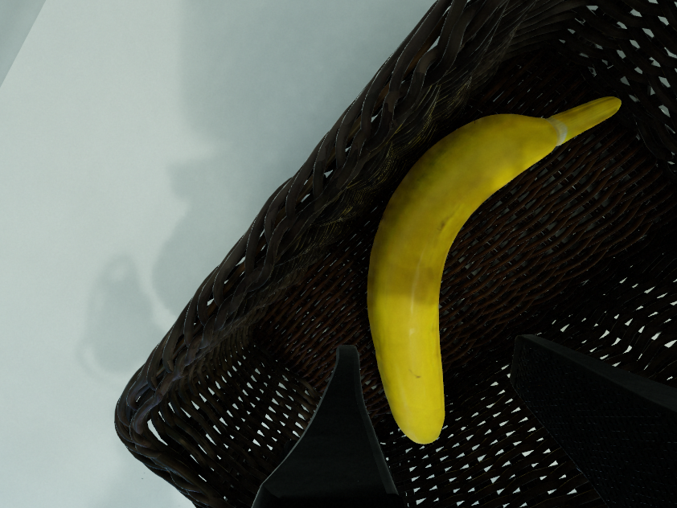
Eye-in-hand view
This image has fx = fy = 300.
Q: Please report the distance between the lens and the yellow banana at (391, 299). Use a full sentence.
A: Relative to the camera, the yellow banana at (391, 299) sits at a depth of 15.0 cm.
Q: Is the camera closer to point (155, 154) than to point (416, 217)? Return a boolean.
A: False
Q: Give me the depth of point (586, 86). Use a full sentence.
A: In this image, the depth of point (586, 86) is roughly 15.5 cm.
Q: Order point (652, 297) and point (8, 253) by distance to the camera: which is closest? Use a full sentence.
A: Between point (8, 253) and point (652, 297), the nearer to the camera turns out to be point (652, 297).
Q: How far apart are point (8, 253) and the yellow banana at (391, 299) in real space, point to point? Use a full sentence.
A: The vector from point (8, 253) to the yellow banana at (391, 299) has a length of 30.7 cm.
